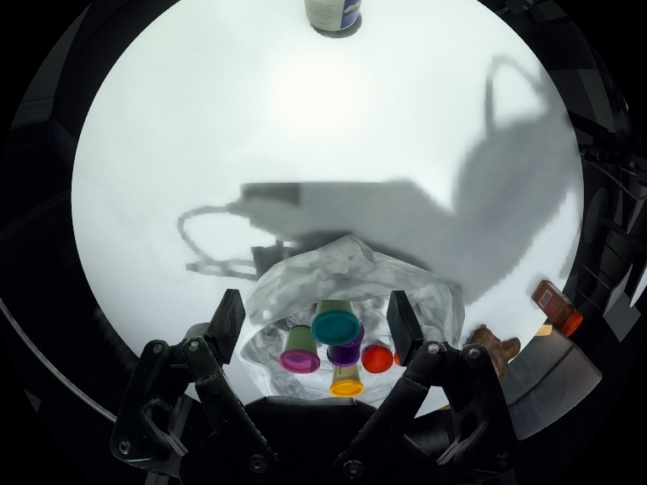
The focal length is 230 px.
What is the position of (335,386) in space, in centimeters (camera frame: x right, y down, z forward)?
(1.7, 20.4, 28.2)

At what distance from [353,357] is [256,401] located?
23.1 cm

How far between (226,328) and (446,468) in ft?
0.36

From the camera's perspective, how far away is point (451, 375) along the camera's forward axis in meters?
0.08

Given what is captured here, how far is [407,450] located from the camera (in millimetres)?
47

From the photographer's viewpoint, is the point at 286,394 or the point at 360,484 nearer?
the point at 360,484

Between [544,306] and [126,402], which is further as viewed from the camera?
[544,306]

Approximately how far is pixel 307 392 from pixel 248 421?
341mm

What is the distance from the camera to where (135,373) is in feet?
0.20

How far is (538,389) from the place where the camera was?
2.162 feet

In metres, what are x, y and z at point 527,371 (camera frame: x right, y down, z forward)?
(1.113, 0.705, 0.754)

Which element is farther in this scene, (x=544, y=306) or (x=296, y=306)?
(x=544, y=306)

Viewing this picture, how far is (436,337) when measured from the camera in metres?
0.09

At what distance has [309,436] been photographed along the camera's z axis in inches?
2.09

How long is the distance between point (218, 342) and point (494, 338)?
0.40 metres

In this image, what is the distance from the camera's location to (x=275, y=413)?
0.199ft

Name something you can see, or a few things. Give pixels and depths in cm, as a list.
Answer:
- red cap spice bottle [554,312]: 22.8 cm
- pink lid play dough tub [294,338]: 26.7 cm

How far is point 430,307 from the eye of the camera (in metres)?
0.22
